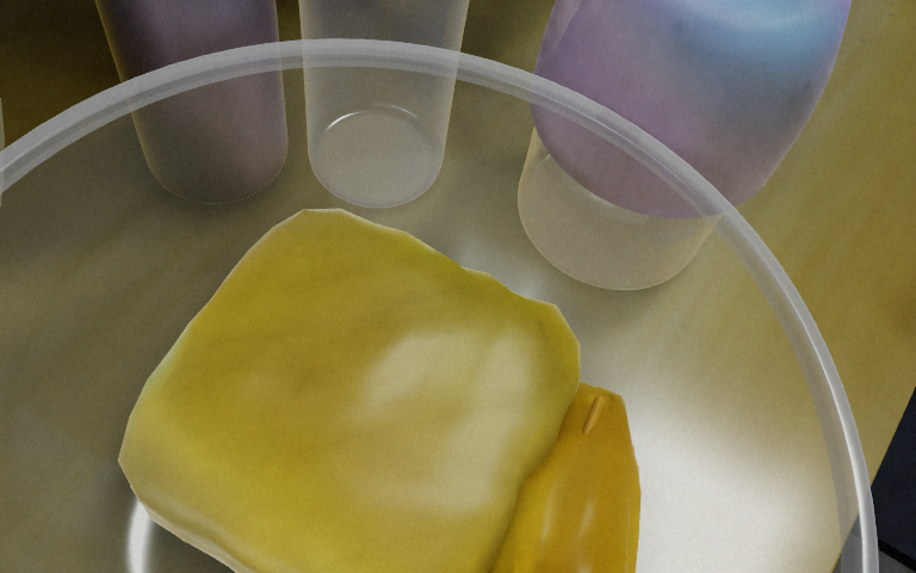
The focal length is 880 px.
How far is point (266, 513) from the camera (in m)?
0.132
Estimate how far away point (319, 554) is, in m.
0.130
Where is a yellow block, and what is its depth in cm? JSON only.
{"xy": [328, 359], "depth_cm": 14.3}
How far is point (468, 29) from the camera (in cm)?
23.3
